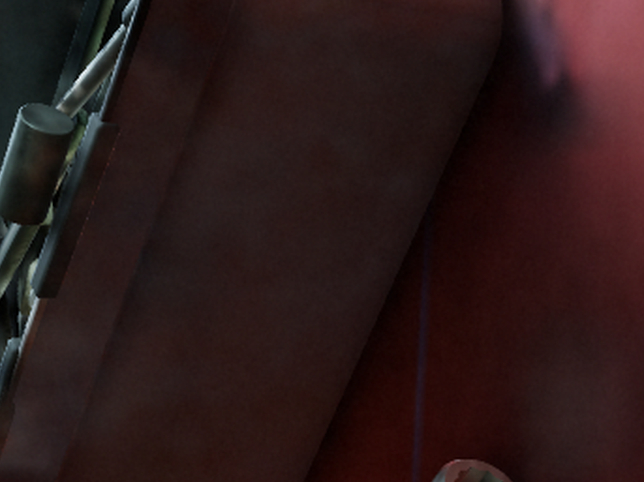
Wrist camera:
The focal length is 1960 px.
Question: Is the distance from the camera to the dark grey metal cylinder near (34,122) smaller than the distance from the camera to the spot at (213,475)? Reply YES or NO.
Answer: YES

Question: I need to know if the spot at (265,10) is closer than 30 centimeters to the camera. Reply YES or NO.
Answer: NO

Question: Out of the spot at (383,301) and the spot at (603,87), which is closer in?
Answer: The spot at (603,87)

Question: From the dark grey metal cylinder near (34,122), how far is the spot at (213,475)?
Answer: ~14.7 centimeters

